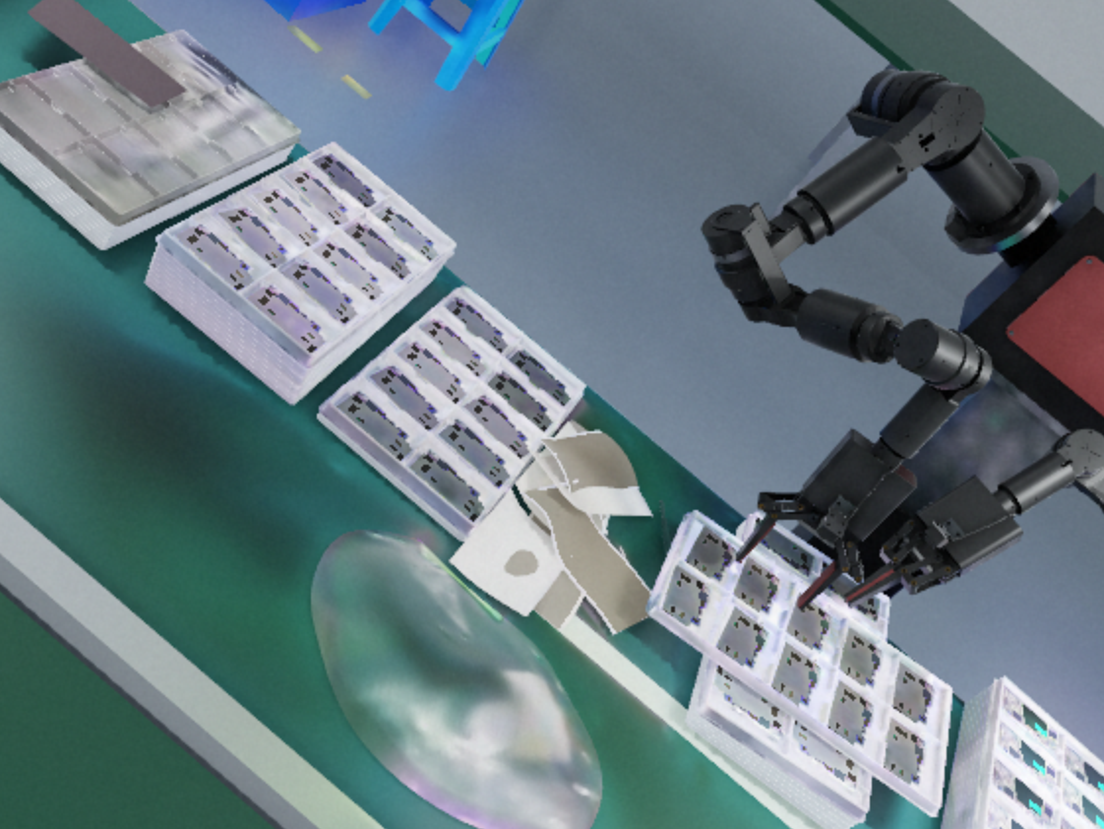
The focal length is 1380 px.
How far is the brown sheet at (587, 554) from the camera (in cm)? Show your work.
Real size ≈ 19.7 cm
Opposite edges: (537, 488), (639, 621)
Size in pixels = sqrt((639 - 537)^2 + (621 - 488)^2) = 168 px
Depth = focal length * real size / size in pixels = 1380 * 19.7 / 168 = 161.8 cm
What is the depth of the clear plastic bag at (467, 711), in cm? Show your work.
Real size ≈ 37.0 cm
Opposite edges: (315, 574), (592, 824)
Size in pixels = sqrt((592 - 315)^2 + (824 - 574)^2) = 373 px
Depth = focal length * real size / size in pixels = 1380 * 37.0 / 373 = 136.9 cm
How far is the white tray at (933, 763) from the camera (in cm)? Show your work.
Real size ≈ 41.3 cm
Opposite edges: (667, 557), (946, 755)
Size in pixels = sqrt((946 - 667)^2 + (755 - 557)^2) = 342 px
Depth = focal length * real size / size in pixels = 1380 * 41.3 / 342 = 166.6 cm
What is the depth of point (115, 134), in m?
1.65
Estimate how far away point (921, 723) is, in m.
1.70
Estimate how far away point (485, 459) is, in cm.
165.5
